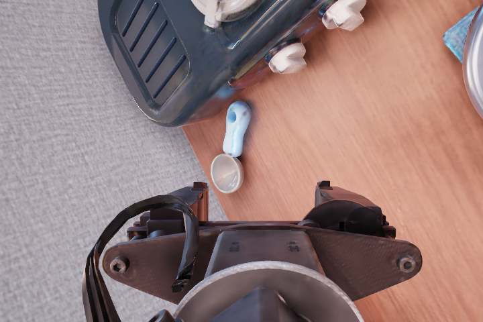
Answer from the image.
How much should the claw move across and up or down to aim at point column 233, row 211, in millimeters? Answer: left by 26 mm, down by 48 mm
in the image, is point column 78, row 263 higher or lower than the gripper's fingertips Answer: lower
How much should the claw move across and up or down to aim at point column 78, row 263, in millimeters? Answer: left by 137 mm, down by 63 mm
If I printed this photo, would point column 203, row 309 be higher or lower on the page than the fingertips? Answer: lower
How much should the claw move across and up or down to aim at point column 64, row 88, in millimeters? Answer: left by 173 mm, up by 71 mm
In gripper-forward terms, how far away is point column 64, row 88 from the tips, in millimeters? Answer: 137 mm
